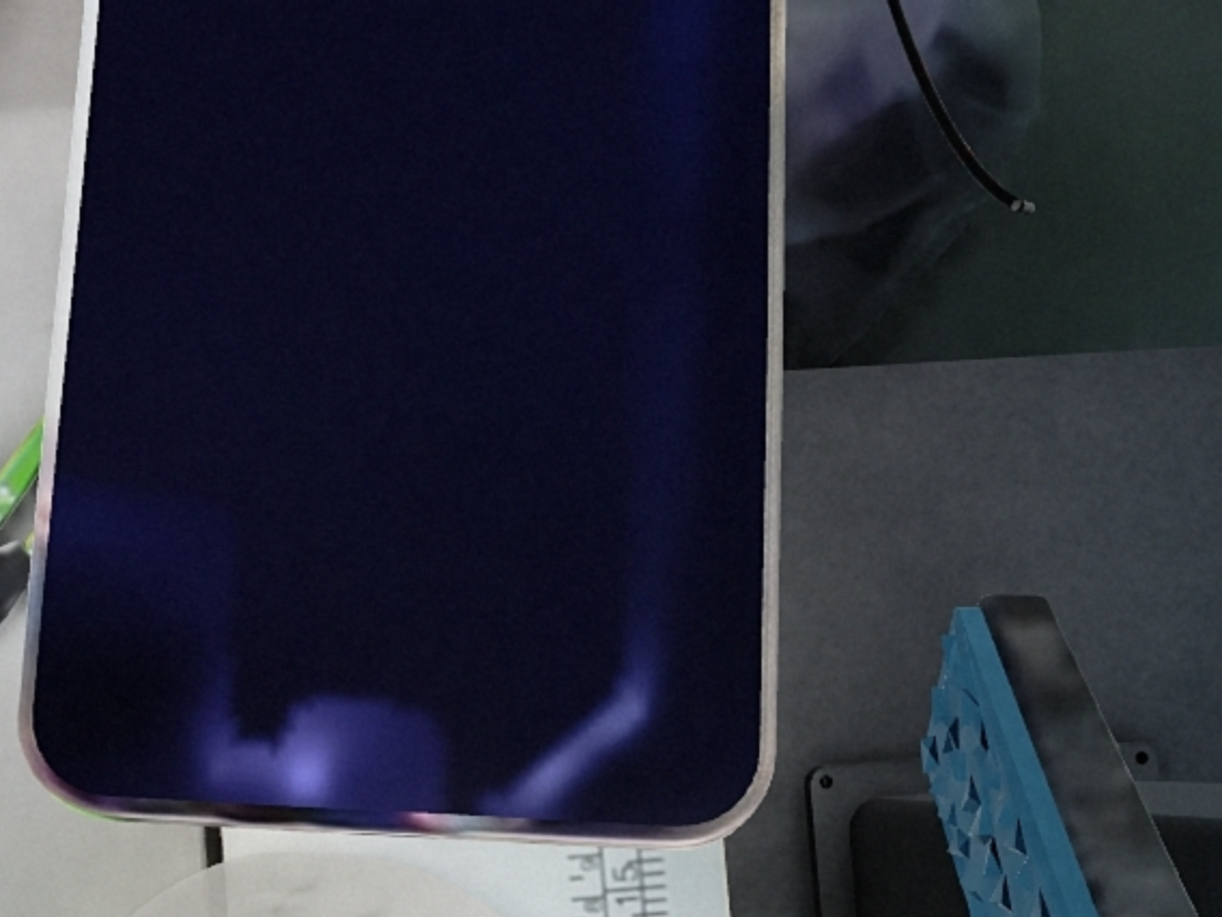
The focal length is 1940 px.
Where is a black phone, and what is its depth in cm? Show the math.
Location: (437, 476)
Opposite edges: (45, 413), (780, 426)
Span in the image = √((780 - 45)² + (426 - 413)²) = 735 px
Physical span ≈ 7.6 cm
Distance from the camera = focal length × physical span / span in the image = 1940 × 7.6 / 735 = 20.1 cm
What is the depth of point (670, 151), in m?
0.206
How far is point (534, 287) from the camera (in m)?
0.203
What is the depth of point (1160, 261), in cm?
129.1
